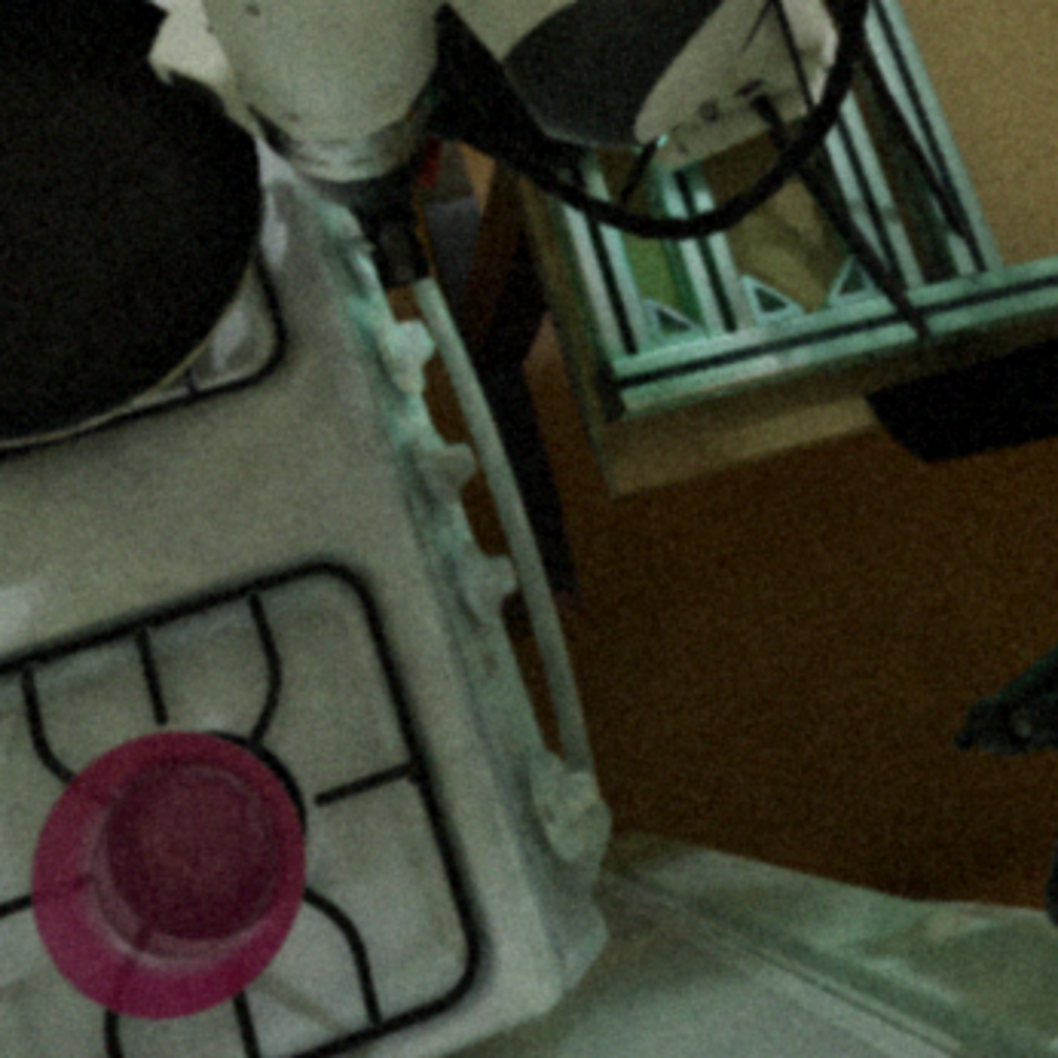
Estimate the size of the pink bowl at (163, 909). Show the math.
Real size ≈ 12.0 cm
Edge pixels: (30, 876), (305, 876)
Size in pixels = 305 - 30 = 275 px
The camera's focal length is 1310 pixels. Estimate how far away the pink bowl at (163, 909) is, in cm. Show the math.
Depth = focal length · real size / size in pixels = 1310 · 12.0 / 275 = 57.2 cm
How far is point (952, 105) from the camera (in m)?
1.052
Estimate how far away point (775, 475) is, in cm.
171.4
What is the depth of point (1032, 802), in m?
1.628
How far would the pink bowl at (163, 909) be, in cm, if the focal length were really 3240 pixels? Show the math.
Depth = focal length · real size / size in pixels = 3240 · 12.0 / 275 = 141.4 cm
